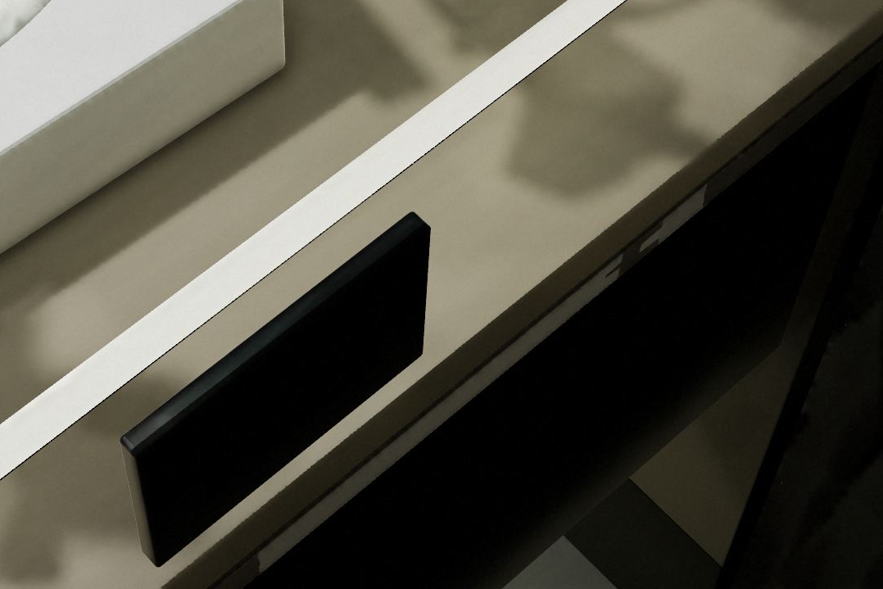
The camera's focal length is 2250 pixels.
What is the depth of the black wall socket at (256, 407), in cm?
74.2
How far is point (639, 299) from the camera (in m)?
0.956
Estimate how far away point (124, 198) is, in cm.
86.1
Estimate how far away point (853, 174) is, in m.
1.045
